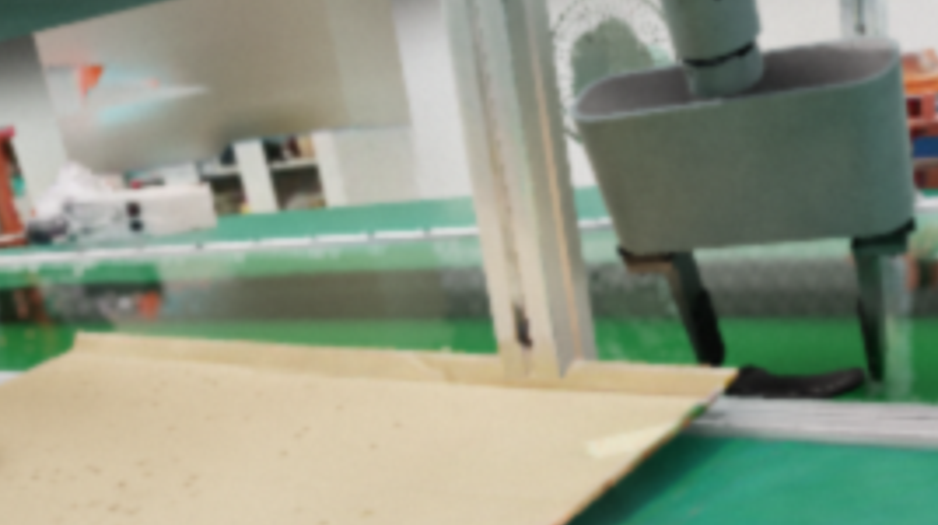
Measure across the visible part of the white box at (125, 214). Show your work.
Actual size: about 29.4 cm
Edges: (63, 221), (213, 205)
Size in the image = sqrt((213 - 63)^2 + (221 - 205)^2) = 151 px
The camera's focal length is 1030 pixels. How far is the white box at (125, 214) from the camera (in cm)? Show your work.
Distance from the camera = focal length * actual size / size in the image = 1030 * 29.4 / 151 = 200.5 cm
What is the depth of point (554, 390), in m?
0.552
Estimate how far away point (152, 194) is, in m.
1.969
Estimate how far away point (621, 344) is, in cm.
74.5
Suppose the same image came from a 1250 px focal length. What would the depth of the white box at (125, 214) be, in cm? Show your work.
Distance from the camera = focal length * actual size / size in the image = 1250 * 29.4 / 151 = 243.4 cm
